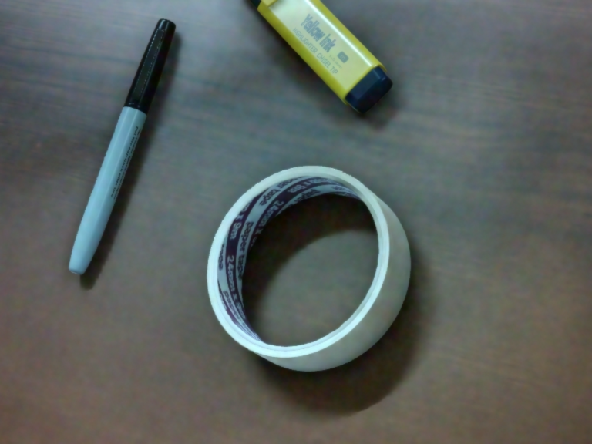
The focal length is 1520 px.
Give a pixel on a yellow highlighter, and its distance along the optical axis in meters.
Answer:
(300,29), 0.729 meters

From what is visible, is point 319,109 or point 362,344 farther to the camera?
point 319,109

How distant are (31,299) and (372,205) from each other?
198mm

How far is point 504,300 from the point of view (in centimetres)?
65.2

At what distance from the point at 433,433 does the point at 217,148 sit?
0.186 meters

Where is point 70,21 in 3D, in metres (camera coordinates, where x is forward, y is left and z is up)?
(0.813, 0.121, 0.107)

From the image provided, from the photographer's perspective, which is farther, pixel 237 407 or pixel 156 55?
pixel 156 55

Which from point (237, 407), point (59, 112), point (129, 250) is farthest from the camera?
point (59, 112)

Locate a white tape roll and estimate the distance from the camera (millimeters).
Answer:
(381,316), 661 millimeters

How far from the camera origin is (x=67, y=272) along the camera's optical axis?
760mm

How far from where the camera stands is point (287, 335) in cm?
69.3

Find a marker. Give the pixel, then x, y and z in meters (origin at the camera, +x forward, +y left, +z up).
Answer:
(109, 195), at (0.752, 0.092, 0.013)

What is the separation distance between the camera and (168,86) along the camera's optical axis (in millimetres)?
770

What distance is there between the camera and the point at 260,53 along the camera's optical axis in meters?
0.751

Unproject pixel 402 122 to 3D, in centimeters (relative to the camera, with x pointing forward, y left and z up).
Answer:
(70.3, -4.9, 4.6)

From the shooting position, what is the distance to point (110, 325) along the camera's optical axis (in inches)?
29.06

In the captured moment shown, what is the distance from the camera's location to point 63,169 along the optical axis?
783mm

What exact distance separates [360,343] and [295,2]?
0.578 ft

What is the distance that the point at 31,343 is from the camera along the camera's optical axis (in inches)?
29.75

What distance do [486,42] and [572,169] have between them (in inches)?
3.08
